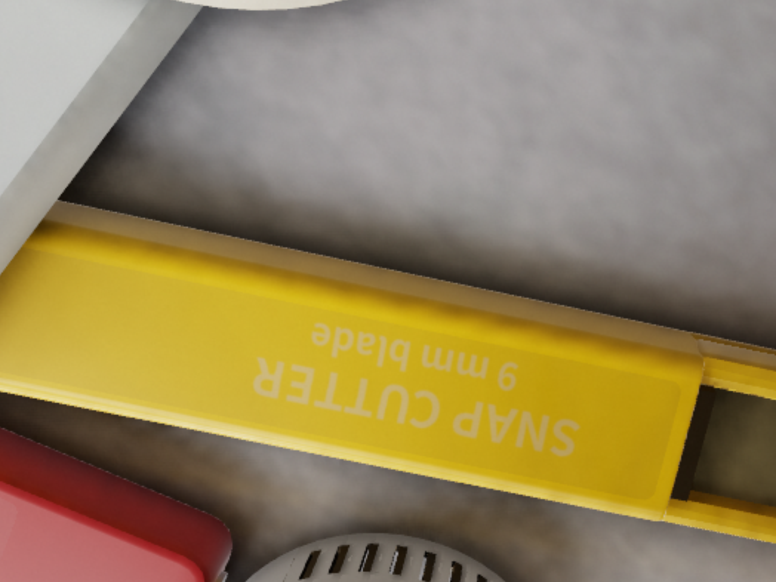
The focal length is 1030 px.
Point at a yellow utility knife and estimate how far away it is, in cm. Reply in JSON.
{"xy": [467, 375], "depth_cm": 8.5}
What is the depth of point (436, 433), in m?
0.086
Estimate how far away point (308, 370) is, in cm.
8.5
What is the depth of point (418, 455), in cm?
8.7
